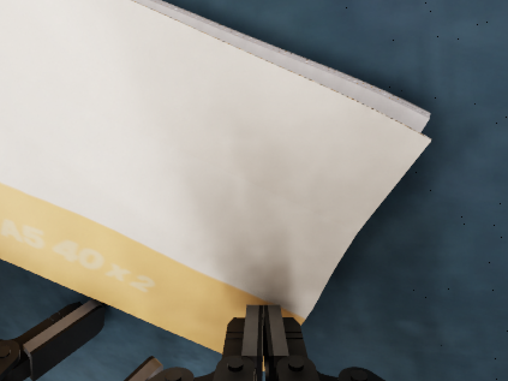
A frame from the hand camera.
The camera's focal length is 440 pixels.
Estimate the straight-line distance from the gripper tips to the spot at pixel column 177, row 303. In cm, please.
4.7 cm.
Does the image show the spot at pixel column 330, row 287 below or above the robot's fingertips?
Above.
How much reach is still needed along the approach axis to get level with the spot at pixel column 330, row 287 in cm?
0.6 cm.
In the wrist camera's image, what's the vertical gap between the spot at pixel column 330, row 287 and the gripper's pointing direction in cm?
1.7 cm up.
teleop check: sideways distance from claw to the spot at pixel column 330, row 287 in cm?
2.7 cm to the right.
